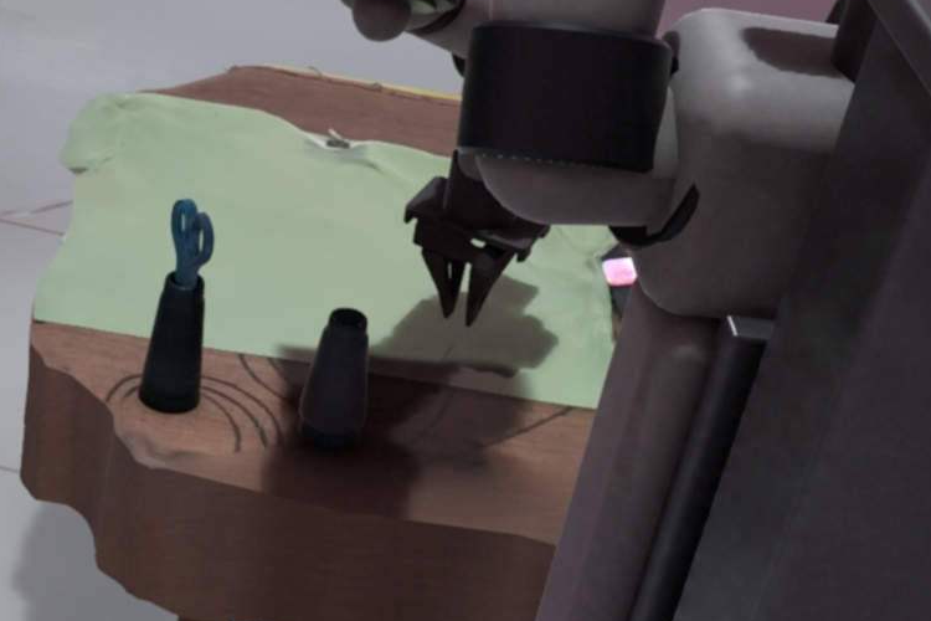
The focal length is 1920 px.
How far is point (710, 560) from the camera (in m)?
0.922
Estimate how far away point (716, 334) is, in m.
0.934
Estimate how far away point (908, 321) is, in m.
0.762
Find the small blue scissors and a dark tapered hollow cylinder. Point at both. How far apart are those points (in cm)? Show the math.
Small blue scissors: pixel (184, 241), depth ~ 137.4 cm
Dark tapered hollow cylinder: pixel (329, 412), depth ~ 140.0 cm
Difference in the image plane ~ 16.2 cm
Depth difference = 140.0 - 137.4 = 2.6 cm
Straight-line distance = sqrt(difference in the image plane**2 + depth difference**2) = sqrt(16.2**2 + 2.6**2) = 16.4 cm
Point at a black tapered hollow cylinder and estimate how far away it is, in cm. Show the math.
Position in the image: (178, 395)
Edge pixels: (168, 414), (175, 275)
Size in pixels = sqrt((175 - 168)**2 + (414 - 275)**2) = 139 px
Physical size ~ 10.5 cm
Depth = focal length * physical size / size in pixels = 1920 * 10.5 / 139 = 145.0 cm
